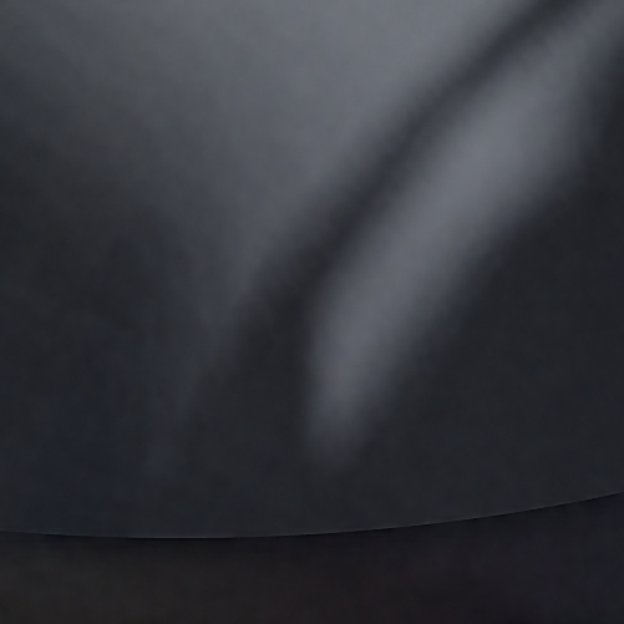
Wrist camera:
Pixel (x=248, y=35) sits 5.0 centimetres from the camera.
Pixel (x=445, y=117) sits 5.4 centimetres from the camera.
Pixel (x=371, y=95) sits 5.3 centimetres from the camera.
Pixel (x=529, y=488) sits 5.5 centimetres from the camera.
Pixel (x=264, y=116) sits 5.0 centimetres from the camera.
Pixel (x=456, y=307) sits 5.4 centimetres from the camera.
